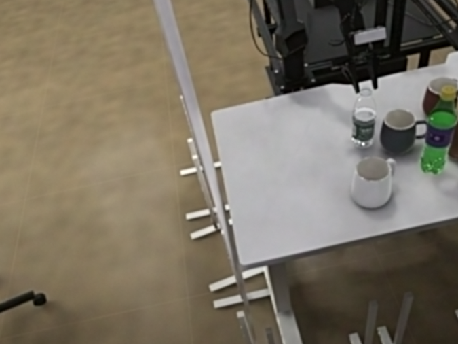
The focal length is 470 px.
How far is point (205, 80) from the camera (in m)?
2.91
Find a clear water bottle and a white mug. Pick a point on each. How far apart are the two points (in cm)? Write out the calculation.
Clear water bottle: pixel (360, 139), depth ≈ 126.1 cm
White mug: pixel (365, 175), depth ≈ 118.7 cm
Difference in the image plane ≈ 10.3 cm
Depth difference = 126.1 - 118.7 = 7.4 cm
Straight-line distance = √(difference in the image plane² + depth difference²) = √(10.3² + 7.4²) = 12.7 cm
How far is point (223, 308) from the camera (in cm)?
188.6
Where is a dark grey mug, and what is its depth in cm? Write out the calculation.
Pixel: (397, 131)
Opposite edges: (398, 153), (407, 110)
Span in the image = √((407 - 398)² + (153 - 110)²) = 44 px
True span ≈ 11.2 cm
Depth = focal length · true span / span in the image = 470 · 11.2 / 44 = 119.6 cm
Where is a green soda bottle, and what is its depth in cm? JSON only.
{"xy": [441, 134], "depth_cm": 108.0}
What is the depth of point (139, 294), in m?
1.99
